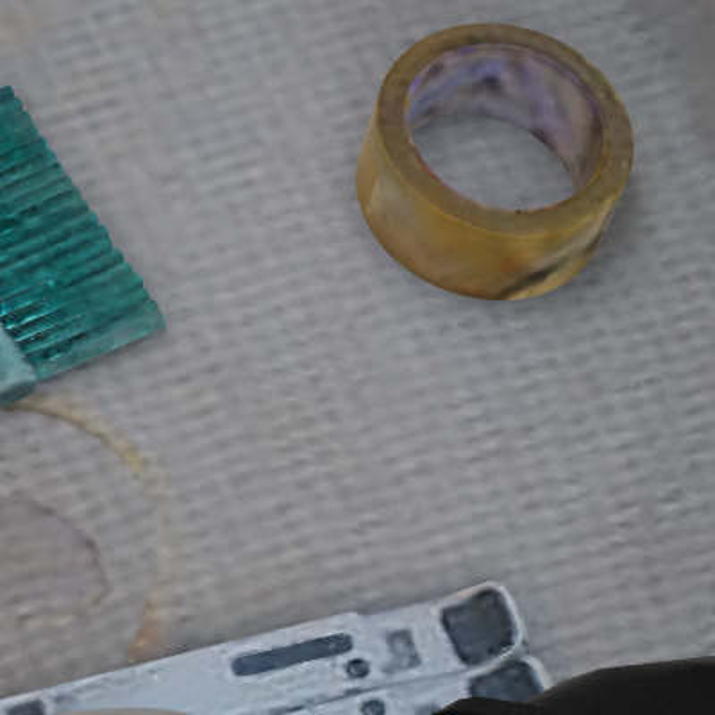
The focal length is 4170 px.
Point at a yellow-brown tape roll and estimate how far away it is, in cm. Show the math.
Pixel: (424, 242)
Opposite edges: (451, 292), (538, 32)
Apparent size = sqrt((538 - 451)**2 + (292 - 32)**2) = 274 px
Physical size ~ 10.9 cm
Distance from the camera = focal length * physical size / apparent size = 4170 * 10.9 / 274 = 165.9 cm
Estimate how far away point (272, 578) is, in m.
1.53
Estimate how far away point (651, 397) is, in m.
1.60
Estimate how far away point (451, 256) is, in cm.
159.0
